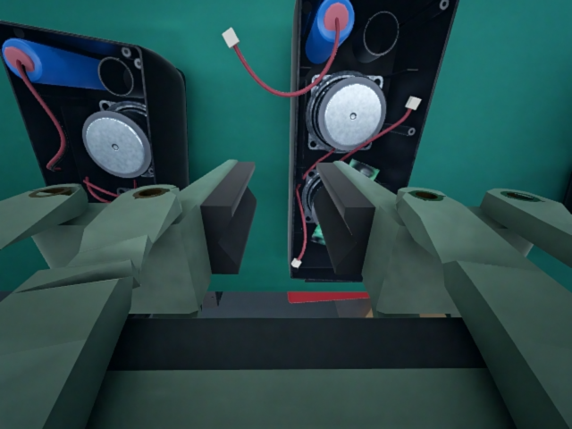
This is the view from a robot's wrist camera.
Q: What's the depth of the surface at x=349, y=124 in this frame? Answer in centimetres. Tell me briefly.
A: Looking through the camera, the surface at x=349, y=124 is about 17.0 cm away.
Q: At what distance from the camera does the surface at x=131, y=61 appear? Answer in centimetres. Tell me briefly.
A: The surface at x=131, y=61 is at a depth of 17.9 cm.
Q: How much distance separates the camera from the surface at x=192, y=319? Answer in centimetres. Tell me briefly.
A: The estimated depth of the surface at x=192, y=319 from the camera is 2.3 cm.
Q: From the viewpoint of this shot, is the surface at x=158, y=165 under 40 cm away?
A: yep
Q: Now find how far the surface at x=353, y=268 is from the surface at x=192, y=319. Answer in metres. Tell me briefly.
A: The straight-line distance between the surface at x=192, y=319 and the surface at x=353, y=268 is 0.048 m.
